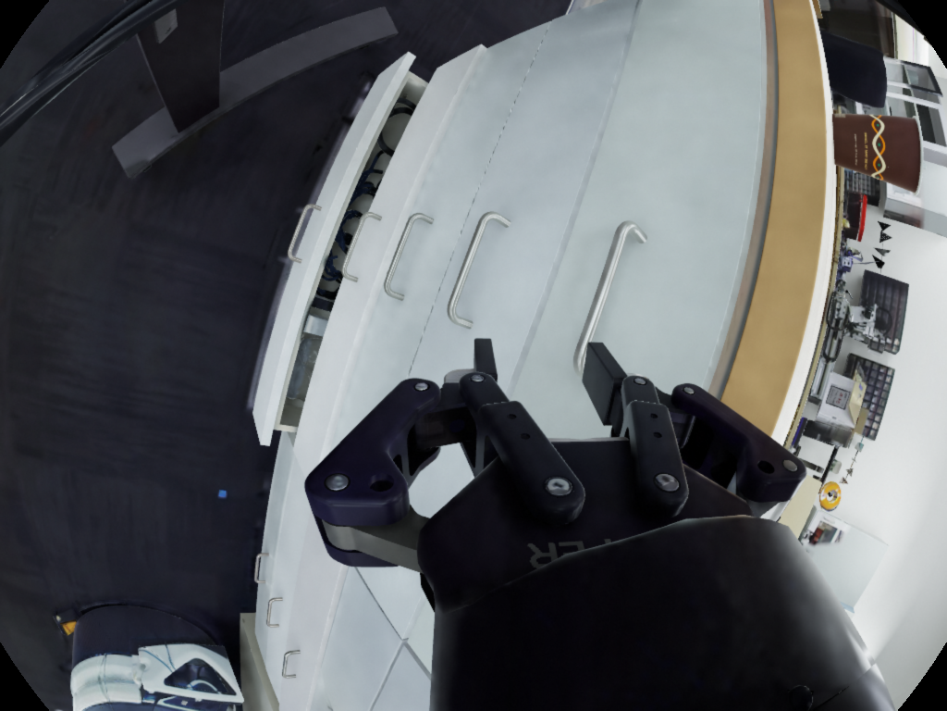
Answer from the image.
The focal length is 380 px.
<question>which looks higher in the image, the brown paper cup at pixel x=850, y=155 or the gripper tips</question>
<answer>The brown paper cup at pixel x=850, y=155</answer>
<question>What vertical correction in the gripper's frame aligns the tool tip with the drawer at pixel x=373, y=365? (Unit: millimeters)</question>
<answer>138 millimeters down</answer>
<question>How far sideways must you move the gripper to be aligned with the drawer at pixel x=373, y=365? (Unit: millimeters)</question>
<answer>158 millimeters left</answer>
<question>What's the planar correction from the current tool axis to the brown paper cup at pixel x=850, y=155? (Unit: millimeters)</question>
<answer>359 millimeters right and 172 millimeters up</answer>
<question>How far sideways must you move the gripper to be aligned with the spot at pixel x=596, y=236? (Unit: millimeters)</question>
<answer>63 millimeters right</answer>
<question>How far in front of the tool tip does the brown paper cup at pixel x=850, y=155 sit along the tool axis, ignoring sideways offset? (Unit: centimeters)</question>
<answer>Approximately 12.3 centimeters</answer>
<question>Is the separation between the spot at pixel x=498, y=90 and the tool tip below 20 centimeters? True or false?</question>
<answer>False</answer>
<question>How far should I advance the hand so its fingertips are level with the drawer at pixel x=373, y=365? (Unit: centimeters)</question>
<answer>Approximately 27.1 centimeters</answer>
